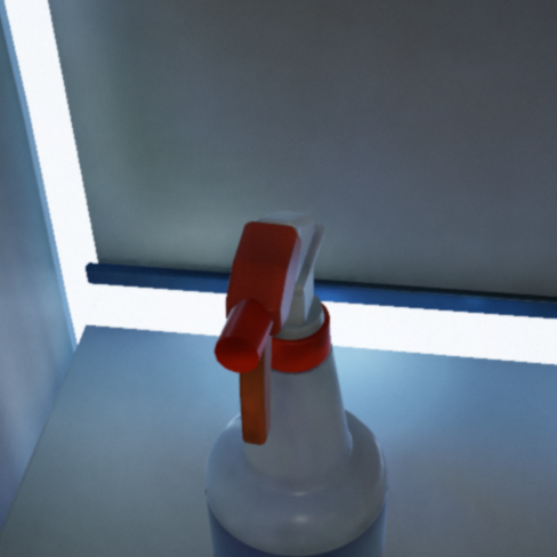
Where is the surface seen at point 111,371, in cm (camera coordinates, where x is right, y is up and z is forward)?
(-12.0, -6.7, 74.5)

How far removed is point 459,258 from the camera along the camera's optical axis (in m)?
0.70

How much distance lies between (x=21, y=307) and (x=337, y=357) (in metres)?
0.23

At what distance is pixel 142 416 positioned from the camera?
71.2 cm

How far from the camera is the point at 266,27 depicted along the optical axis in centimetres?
60.8

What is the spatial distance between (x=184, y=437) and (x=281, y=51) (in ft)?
0.86

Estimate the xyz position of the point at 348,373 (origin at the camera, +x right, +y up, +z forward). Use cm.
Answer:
(4.9, -6.7, 73.6)

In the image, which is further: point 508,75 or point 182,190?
point 182,190

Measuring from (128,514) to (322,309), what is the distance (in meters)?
0.29

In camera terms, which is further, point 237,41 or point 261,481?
point 237,41

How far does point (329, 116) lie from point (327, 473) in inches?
10.32

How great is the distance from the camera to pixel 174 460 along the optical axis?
0.68m

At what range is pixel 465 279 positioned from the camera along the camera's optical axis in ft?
2.33

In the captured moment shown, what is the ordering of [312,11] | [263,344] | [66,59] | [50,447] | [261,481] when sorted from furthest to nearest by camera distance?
[50,447] > [66,59] > [312,11] > [261,481] > [263,344]

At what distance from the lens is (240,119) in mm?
653

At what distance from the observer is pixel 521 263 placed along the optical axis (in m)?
0.69

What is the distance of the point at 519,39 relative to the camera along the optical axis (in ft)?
1.93

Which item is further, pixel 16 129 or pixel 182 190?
pixel 182 190

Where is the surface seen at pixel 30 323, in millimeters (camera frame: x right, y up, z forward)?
(-160, -29, 670)

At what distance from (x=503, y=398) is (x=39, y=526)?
318mm

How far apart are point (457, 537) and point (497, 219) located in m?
0.20

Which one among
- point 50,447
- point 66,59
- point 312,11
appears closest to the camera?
point 312,11

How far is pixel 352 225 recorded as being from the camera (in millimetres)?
695
